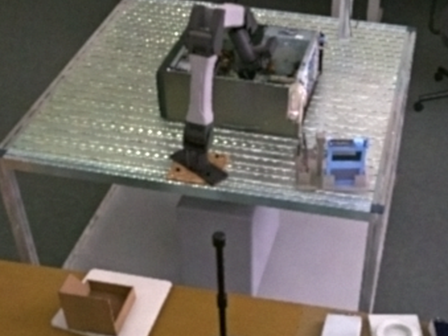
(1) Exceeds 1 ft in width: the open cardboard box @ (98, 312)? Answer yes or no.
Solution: No
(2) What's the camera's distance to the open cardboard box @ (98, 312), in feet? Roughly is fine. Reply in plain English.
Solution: From the viewpoint of this photo, the open cardboard box @ (98, 312) is 6 ft away.
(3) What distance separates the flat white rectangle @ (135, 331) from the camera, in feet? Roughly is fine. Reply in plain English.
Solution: The distance between the camera and the flat white rectangle @ (135, 331) comes out to 6 ft.
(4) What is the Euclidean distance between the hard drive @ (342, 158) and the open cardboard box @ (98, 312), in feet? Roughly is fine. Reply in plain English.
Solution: The actual distance between the hard drive @ (342, 158) and the open cardboard box @ (98, 312) is close to 3 ft.
